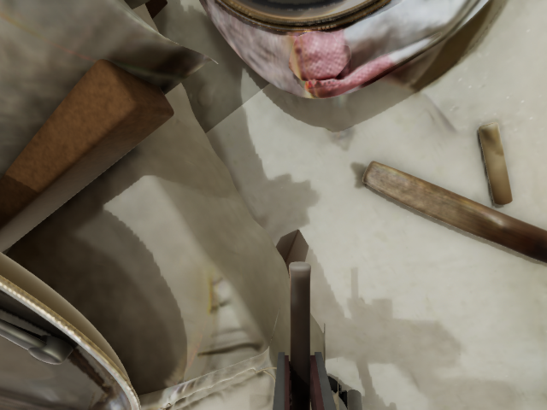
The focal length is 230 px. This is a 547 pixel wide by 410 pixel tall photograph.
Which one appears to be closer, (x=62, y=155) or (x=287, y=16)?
(x=62, y=155)

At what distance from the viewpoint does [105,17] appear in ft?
0.295

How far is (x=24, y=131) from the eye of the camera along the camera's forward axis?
4.67 inches

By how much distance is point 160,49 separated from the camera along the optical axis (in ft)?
0.348

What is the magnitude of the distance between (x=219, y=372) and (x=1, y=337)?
16.6 cm

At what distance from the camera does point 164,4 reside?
0.365 m

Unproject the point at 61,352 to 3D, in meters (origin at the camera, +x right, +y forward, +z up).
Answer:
(-0.140, 0.162, -0.098)

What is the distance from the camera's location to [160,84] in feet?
0.412

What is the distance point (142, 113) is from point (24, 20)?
43 mm

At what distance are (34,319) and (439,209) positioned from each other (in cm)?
42.6

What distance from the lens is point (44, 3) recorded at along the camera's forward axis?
0.279 ft

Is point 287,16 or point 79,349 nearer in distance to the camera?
point 79,349

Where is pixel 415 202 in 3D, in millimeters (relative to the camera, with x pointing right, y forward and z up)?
(205, 323, 3)

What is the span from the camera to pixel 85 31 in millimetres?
92

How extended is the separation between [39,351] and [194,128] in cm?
19.4

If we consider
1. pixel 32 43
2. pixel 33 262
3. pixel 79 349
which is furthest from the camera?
pixel 33 262

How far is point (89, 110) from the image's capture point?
0.359 feet

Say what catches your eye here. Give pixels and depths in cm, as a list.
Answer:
- brown wooden bar [392,182]: 32.3 cm
- dark grey utensil [52,346]: 16.0 cm
- plate [335,23]: 23.4 cm
- wooden peg [491,130]: 28.6 cm
